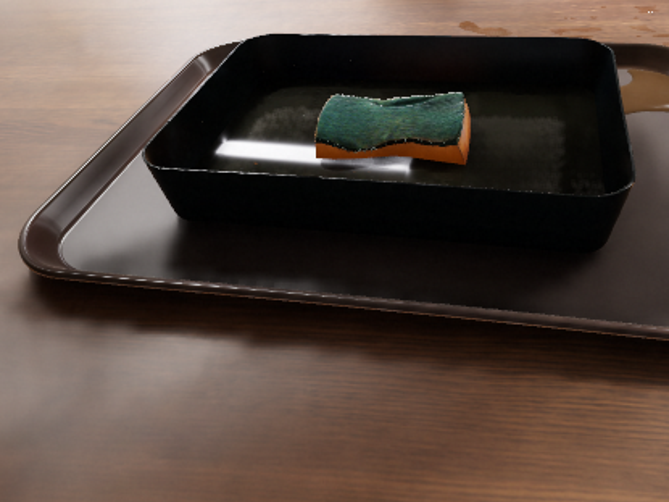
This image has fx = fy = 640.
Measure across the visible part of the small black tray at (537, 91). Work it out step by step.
Real size: about 27.8 cm
Edge pixels: (153, 137), (631, 146)
Size in the image = sqrt((631 - 153)^2 + (146 - 137)^2) = 478 px
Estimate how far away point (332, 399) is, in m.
0.28
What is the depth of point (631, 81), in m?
0.48
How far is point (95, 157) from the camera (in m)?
0.42
